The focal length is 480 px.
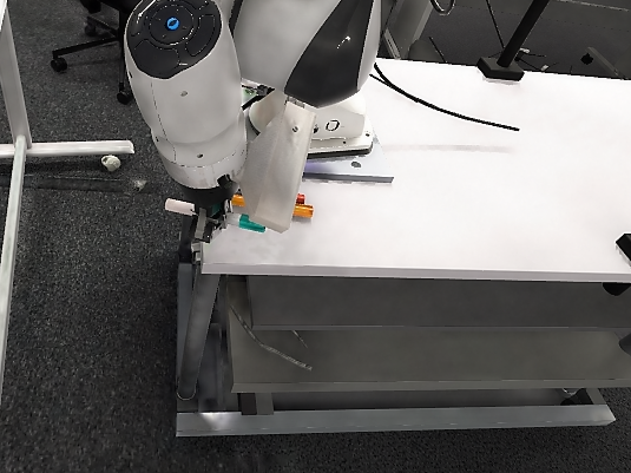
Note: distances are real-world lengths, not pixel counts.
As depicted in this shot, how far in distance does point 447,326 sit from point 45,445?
3.084 ft

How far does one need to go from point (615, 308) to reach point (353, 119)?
2.161 feet

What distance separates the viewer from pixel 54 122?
1.76 metres

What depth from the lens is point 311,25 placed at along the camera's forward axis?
0.36 meters

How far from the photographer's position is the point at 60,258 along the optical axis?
4.602 ft

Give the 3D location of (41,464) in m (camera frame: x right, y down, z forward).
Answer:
(-0.636, 0.519, 1.077)

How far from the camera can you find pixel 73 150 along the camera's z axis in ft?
5.15

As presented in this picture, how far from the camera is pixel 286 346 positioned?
108.7 centimetres

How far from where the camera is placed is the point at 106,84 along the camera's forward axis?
2001mm

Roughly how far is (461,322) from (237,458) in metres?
0.65

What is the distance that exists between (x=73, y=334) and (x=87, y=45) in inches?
54.46

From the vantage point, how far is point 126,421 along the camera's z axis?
1.19m

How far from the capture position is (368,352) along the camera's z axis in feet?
3.74

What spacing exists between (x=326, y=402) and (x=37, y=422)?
720mm

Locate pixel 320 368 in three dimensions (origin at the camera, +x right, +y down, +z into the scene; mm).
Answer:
(-5, 271, 1079)

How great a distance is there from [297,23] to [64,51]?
2.04 m

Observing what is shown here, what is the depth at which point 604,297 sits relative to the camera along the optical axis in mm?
1097

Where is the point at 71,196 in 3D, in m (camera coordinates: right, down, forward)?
(-0.862, -0.142, 1.560)
